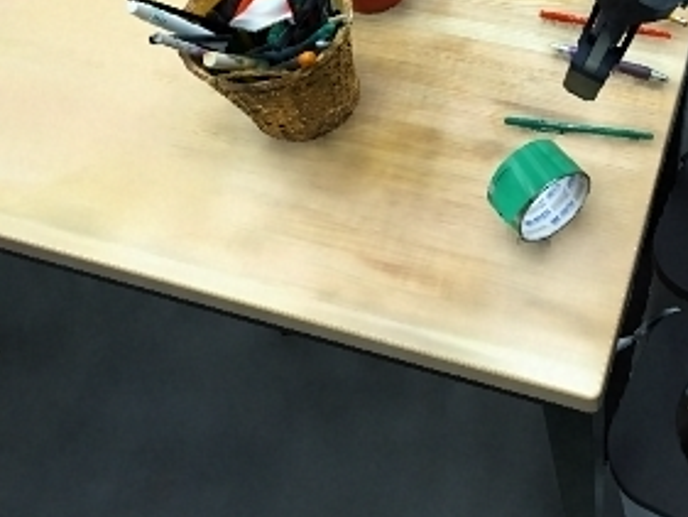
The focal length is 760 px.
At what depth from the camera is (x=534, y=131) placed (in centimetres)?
74.7

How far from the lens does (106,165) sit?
2.867ft

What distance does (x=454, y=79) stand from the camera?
80.9 cm

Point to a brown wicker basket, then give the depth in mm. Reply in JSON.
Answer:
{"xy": [314, 106], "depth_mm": 773}

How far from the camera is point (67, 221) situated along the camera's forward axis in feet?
2.784

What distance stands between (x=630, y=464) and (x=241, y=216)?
1.982ft

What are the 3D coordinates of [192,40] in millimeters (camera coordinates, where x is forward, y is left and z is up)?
(752, 132, 205)

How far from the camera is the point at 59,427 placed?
1.946 metres

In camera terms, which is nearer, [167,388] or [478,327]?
[478,327]

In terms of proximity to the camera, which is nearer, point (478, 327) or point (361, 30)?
point (478, 327)

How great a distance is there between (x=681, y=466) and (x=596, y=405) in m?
0.450

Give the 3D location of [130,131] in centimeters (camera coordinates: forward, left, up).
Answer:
(89.1, 21.1, 14.0)

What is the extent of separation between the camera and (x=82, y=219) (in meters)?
0.845

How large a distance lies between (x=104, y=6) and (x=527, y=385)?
70.9 cm

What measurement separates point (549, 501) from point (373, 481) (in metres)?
0.362

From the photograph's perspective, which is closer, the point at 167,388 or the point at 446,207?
the point at 446,207

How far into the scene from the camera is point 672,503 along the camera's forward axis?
0.955 m

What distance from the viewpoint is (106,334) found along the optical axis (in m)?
2.033
